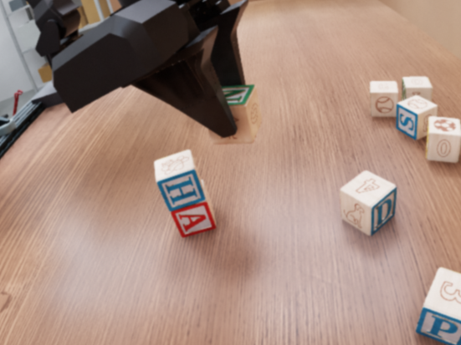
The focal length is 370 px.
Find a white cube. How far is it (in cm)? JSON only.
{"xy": [374, 200], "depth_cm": 24.3}
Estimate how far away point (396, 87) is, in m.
0.365
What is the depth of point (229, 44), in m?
0.234
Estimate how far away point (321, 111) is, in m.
0.408
